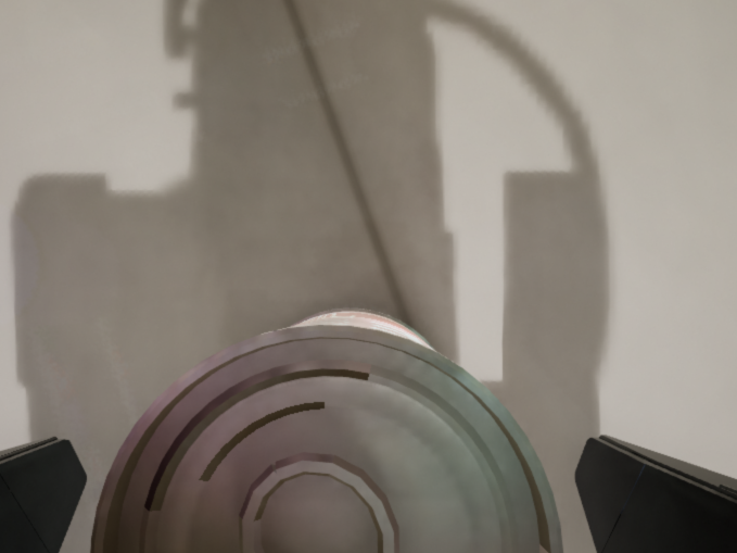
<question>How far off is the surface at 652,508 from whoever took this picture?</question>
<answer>Roughly 3.0 inches</answer>
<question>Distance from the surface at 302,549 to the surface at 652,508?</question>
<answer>Roughly 1.8 inches</answer>
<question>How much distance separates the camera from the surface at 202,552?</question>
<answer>Roughly 2.8 inches</answer>
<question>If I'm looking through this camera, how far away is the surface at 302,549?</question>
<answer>Roughly 2.8 inches</answer>
